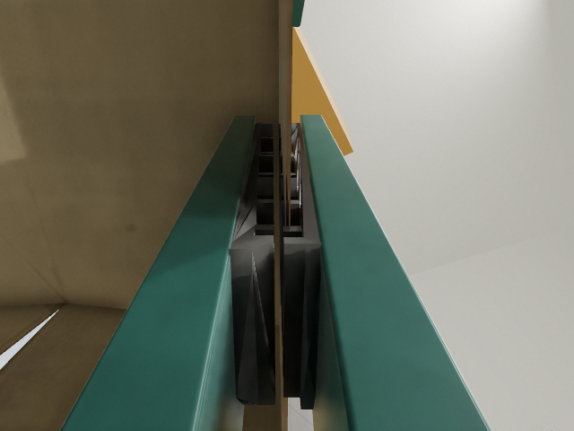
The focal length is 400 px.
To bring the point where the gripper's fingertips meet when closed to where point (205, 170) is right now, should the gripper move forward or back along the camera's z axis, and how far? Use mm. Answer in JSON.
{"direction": "back", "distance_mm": 28}

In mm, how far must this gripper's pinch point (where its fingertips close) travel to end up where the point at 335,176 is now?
31

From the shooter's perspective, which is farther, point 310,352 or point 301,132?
point 301,132

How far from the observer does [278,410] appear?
0.322 ft

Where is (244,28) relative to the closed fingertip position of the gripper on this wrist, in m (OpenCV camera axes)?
(-0.007, -0.030, 0.001)

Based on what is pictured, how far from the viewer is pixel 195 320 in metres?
0.029

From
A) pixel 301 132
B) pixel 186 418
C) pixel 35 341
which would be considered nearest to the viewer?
pixel 186 418

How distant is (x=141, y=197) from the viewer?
0.103 metres

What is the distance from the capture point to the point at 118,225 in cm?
10.9

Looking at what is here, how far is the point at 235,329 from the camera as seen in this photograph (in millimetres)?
38

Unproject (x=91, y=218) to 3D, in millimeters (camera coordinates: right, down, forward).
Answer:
(-55, 1, 108)

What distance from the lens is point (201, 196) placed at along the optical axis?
46 mm

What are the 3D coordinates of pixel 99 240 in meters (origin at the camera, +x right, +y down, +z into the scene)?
(-0.054, 0.007, 0.112)

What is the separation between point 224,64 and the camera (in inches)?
3.34

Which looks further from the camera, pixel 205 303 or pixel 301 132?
pixel 301 132

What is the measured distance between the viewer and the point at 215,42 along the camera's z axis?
8.3 cm

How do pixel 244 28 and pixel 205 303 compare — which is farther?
pixel 244 28

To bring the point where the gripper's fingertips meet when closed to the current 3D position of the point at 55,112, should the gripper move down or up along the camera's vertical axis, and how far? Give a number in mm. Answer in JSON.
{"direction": "up", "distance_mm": 17}

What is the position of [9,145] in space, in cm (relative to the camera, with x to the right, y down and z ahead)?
(-7.3, -1.8, 10.0)

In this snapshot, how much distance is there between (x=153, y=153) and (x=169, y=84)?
1.8 centimetres

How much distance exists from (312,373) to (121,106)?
0.079 meters

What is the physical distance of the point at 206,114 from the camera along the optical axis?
0.297ft

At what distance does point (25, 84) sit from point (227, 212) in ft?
0.266

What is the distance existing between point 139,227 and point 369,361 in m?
0.095

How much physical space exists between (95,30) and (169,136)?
27mm

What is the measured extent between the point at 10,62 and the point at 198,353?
0.098 metres

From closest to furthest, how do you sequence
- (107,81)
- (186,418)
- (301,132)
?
(186,418) → (301,132) → (107,81)
